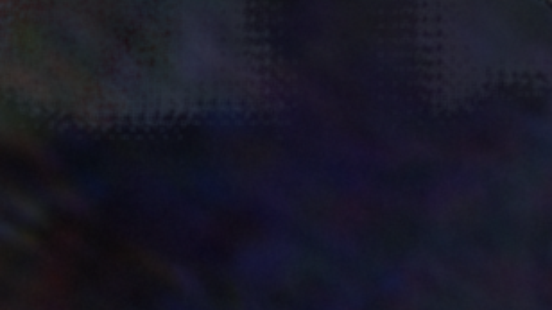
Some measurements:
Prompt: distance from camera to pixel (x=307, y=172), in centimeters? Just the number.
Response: 9.9

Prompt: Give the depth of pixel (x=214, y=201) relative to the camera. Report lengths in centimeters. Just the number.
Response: 10.0

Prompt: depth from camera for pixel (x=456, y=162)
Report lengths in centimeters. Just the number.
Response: 9.8

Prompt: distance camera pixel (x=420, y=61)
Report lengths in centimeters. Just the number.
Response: 9.8

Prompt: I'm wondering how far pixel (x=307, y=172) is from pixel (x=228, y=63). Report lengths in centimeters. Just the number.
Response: 0.9

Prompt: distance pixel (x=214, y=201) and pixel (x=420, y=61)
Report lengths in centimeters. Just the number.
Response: 1.6

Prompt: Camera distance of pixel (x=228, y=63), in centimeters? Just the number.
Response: 9.9

